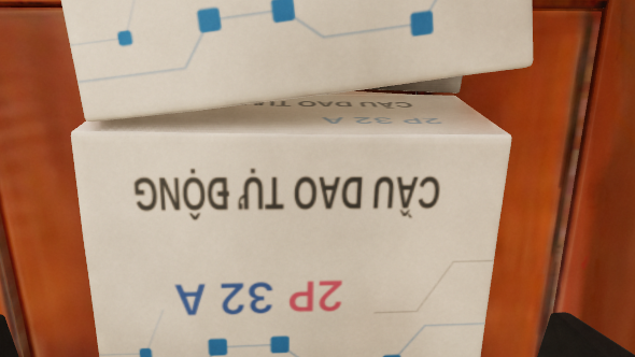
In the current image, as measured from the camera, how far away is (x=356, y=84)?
95 mm

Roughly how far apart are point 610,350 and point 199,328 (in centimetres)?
7.0

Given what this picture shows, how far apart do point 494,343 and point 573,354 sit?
0.105 meters

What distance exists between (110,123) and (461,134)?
0.061 m

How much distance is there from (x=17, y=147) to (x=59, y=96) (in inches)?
0.82

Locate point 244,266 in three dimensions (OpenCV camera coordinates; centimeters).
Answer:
(-1.3, 1.6, 10.6)

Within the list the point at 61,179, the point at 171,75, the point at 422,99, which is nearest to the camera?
the point at 171,75

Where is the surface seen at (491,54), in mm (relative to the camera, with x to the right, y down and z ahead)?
(28, -20, 95)

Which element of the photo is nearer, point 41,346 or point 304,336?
point 304,336

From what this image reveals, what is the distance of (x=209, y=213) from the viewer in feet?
0.336

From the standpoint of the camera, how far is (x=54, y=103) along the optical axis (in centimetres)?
16.6

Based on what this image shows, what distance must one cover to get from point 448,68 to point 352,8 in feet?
0.060

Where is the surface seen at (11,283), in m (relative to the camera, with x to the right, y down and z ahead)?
(-0.099, 0.034, 0.187)

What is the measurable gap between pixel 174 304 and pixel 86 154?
32mm

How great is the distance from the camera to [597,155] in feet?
0.580

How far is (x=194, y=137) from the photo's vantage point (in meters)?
0.098

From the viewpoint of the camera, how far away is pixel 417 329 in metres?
0.112

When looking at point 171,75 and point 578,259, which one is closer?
point 171,75

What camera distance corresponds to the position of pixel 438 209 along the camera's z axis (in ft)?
0.341

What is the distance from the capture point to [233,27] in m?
0.092

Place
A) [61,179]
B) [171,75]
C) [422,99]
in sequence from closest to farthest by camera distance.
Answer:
1. [171,75]
2. [422,99]
3. [61,179]

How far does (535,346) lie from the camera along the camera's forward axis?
0.200 metres
